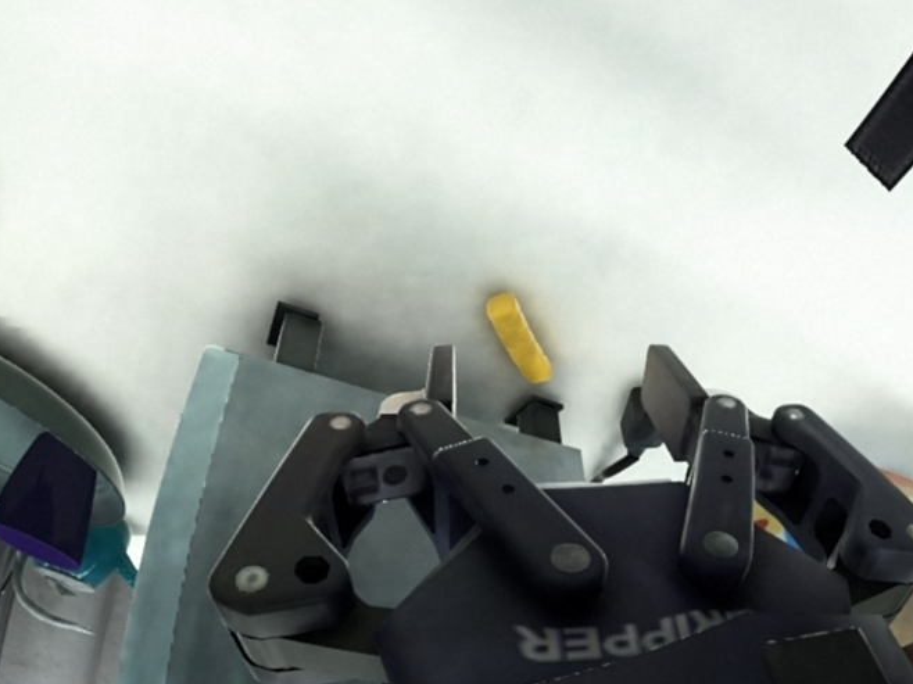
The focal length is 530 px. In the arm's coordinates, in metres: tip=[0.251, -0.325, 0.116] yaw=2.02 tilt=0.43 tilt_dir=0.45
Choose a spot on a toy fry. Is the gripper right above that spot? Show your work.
Toy fry: at (518, 335)
Where the gripper would land: (535, 265)
Gap right in the picture ≈ -0.006 m
Gap up in the picture ≈ -0.029 m
Picture right, in the arm's axes = (cos(yaw), sin(yaw)) = (cos(2.02), sin(2.02)) = (-0.434, 0.901)
Picture up, in the arm's axes = (-sin(yaw), cos(yaw)) = (-0.901, -0.434)
Move = gap right × picture right + gap up × picture up = -0.006 × (-0.434, 0.901) + (-0.029) × (-0.901, -0.434) = (0.029, 0.007) m
Target = tip + move = (0.251, -0.325) + (0.029, 0.007) = (0.280, -0.318) m
Length of the move = √(0.029² + 0.007²) = 0.030 m
Lined up (within 0.02 m)? 0.030 ≥ 0.02, so no
